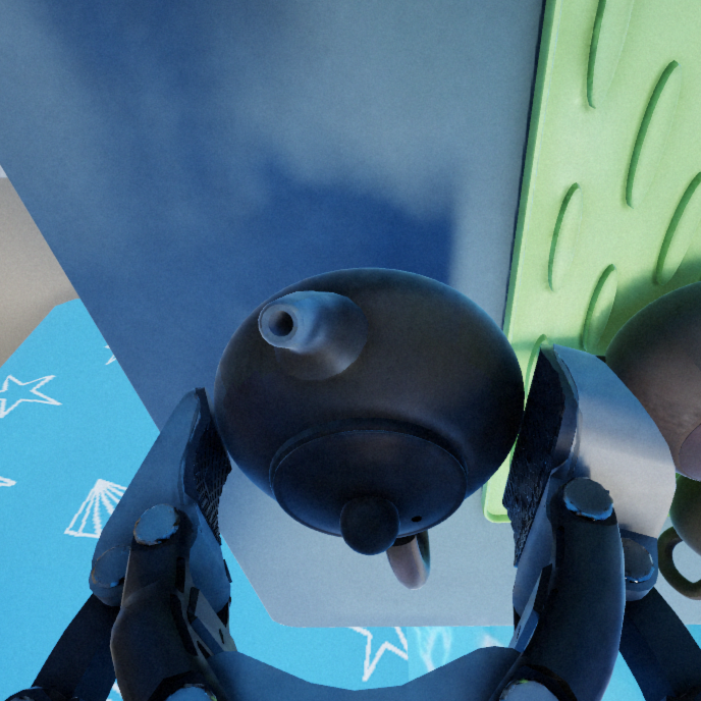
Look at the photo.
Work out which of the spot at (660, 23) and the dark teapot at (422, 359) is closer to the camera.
The dark teapot at (422, 359).
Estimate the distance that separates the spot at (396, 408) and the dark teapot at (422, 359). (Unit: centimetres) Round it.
About 1cm.
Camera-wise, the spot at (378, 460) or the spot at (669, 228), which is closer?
The spot at (378, 460).
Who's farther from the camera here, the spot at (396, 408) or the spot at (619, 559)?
The spot at (396, 408).
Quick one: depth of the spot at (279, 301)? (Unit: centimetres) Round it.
About 7cm.
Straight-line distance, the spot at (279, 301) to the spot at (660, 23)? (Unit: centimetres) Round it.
About 13cm.
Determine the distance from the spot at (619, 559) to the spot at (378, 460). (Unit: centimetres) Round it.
About 5cm.
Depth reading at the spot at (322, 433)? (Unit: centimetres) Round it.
About 9cm.
